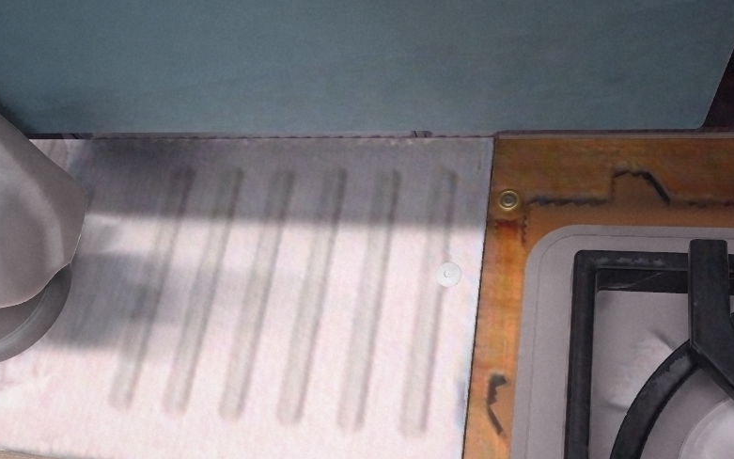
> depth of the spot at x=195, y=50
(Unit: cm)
19.5 centimetres
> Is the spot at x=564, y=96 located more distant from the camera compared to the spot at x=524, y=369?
no
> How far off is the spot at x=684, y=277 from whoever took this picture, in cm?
22.2 centimetres
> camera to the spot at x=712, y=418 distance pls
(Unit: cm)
20.6 centimetres
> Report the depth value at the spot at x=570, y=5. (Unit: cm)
16.2 centimetres
